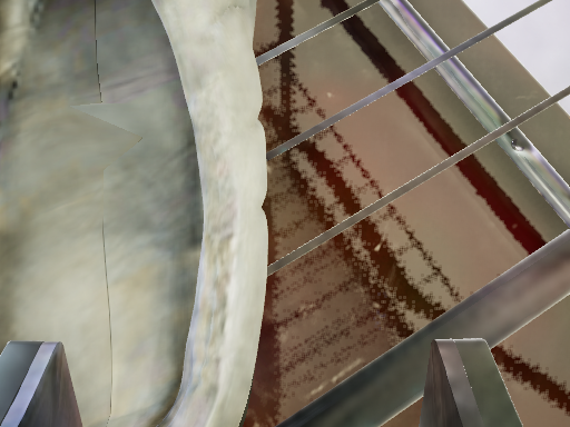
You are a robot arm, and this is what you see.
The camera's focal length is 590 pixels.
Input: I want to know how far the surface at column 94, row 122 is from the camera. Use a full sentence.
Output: The range from the camera to the surface at column 94, row 122 is 14.5 centimetres.
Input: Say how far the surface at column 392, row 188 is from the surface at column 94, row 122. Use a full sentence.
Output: The distance from the surface at column 392, row 188 to the surface at column 94, row 122 is 21.1 centimetres.
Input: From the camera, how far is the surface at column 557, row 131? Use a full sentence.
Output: Relative to the camera, the surface at column 557, row 131 sits at a depth of 33.9 centimetres.
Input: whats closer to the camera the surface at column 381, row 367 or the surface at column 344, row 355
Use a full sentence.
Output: In this photo, of the surface at column 381, row 367 and the surface at column 344, row 355, the one closer to the camera is the surface at column 381, row 367.
